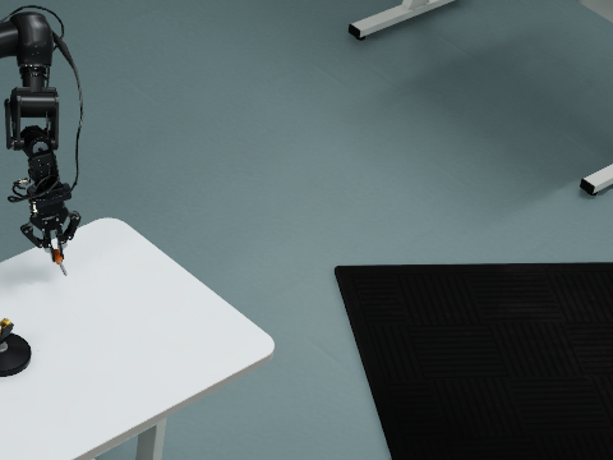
Query: Has the spot at (253, 168) got more than 5m of space between it and the camera? Return JSON.
Result: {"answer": true}
Query: How far is the spot at (45, 429) away from the spot at (405, 271), in m? Round it. Return JSON.
Result: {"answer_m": 2.0}
Query: How much farther away does the spot at (226, 456) sit than the spot at (45, 429), in m? Round it. Return JSON.
Result: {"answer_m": 1.1}
Query: Which is nearer to the camera, would you say: the spot at (405, 271) or the spot at (96, 438)? Return JSON.
Result: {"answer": "spot at (96, 438)"}
Query: What's the 3D distance the spot at (96, 438) to the spot at (178, 398), in m? Round it. Return JSON.
Result: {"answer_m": 0.2}
